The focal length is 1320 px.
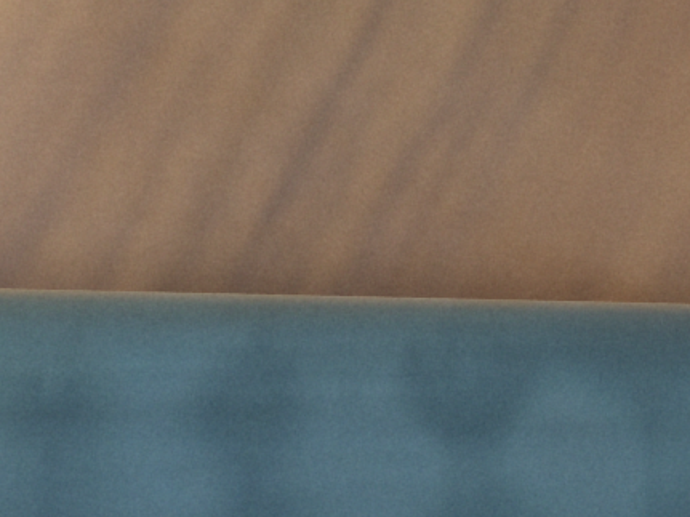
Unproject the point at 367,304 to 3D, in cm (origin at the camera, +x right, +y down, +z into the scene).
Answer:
(0.1, 0.2, 7.0)

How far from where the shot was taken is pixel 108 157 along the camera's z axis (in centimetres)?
11.6

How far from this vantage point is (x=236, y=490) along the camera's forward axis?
62mm

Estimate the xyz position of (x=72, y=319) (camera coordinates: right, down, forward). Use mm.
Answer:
(-14, 3, 68)

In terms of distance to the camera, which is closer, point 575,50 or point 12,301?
point 12,301

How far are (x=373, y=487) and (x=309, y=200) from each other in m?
0.055

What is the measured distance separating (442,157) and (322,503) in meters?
0.057

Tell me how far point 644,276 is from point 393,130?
0.082ft

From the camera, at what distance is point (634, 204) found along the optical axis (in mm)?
112

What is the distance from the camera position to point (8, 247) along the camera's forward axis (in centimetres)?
11.4

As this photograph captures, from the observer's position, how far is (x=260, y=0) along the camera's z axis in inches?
4.65

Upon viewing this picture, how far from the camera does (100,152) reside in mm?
116

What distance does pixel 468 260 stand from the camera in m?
0.112

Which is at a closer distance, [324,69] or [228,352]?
[228,352]

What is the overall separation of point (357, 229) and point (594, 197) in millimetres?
21

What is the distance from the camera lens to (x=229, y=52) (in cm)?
11.7

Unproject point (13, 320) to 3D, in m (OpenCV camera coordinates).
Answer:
(-0.017, 0.003, 0.068)

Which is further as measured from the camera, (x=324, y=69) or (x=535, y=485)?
(x=324, y=69)

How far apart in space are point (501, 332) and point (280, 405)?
1.2 cm

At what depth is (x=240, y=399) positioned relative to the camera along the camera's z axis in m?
0.064
